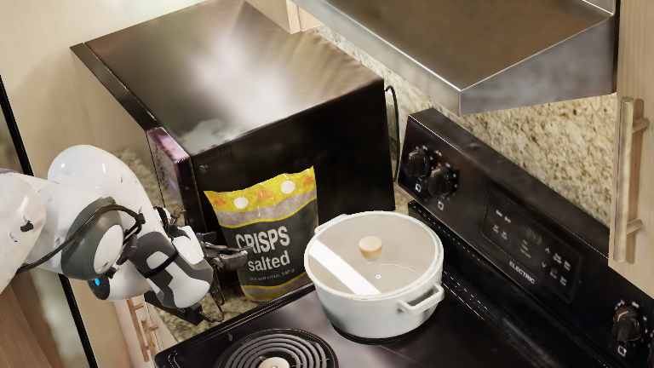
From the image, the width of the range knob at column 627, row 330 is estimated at 0.04 m.
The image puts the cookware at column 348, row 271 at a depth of 1.88 m.
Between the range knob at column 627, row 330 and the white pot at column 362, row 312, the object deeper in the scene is the white pot.
